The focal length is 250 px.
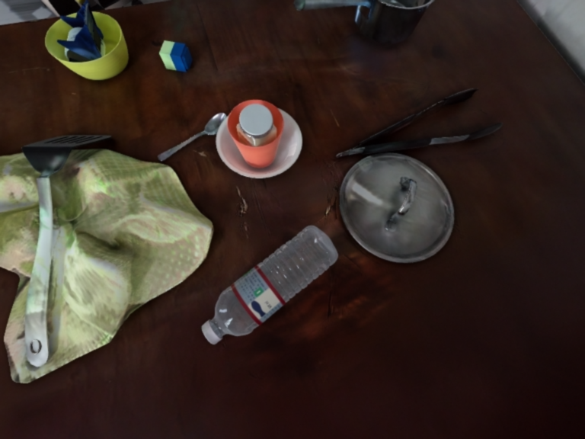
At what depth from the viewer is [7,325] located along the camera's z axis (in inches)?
12.75

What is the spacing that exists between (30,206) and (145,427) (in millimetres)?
335

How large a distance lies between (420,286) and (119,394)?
437 millimetres

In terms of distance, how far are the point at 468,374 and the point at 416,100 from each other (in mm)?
472

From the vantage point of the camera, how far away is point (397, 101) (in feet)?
1.595

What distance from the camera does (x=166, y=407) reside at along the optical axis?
1.031 ft

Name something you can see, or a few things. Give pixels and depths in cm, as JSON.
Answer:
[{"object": "spatula", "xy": [55, 152], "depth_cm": 33.9}, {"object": "clear plastic bottle", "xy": [294, 269], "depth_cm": 31.2}, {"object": "silver pot lid", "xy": [385, 213], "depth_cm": 40.1}]

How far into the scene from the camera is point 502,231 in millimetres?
418

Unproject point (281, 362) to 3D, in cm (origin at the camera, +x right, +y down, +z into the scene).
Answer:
(-1.5, 19.4, 33.8)

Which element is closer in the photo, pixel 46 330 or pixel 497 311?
pixel 46 330

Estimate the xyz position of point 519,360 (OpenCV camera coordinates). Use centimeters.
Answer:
(32.6, 20.2, 35.9)

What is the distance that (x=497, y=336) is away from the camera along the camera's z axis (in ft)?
1.202

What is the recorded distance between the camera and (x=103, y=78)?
0.447 metres

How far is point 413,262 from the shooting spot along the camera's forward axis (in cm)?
39.2

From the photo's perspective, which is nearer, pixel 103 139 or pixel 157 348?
pixel 157 348

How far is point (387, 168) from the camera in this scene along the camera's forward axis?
431 millimetres

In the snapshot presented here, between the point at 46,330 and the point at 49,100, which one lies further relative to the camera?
the point at 49,100

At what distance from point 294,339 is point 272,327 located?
0.035 metres
